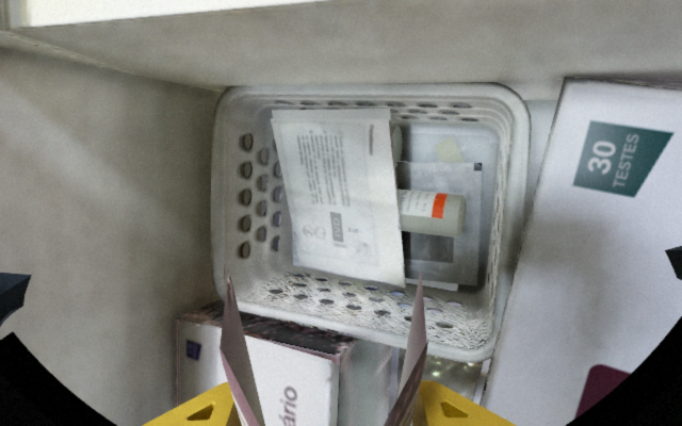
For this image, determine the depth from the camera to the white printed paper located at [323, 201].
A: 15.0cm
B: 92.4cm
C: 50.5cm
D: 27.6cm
D
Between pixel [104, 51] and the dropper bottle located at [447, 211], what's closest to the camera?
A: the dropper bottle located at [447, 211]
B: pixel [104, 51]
B
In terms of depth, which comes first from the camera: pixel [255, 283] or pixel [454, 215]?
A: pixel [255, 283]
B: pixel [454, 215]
B
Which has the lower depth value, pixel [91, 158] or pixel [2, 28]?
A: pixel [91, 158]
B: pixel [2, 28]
B
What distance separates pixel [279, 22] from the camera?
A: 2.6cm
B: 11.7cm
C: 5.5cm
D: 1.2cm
B
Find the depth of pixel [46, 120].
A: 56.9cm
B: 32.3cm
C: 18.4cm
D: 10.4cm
C
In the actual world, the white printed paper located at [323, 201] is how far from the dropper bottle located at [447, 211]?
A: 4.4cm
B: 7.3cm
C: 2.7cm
B
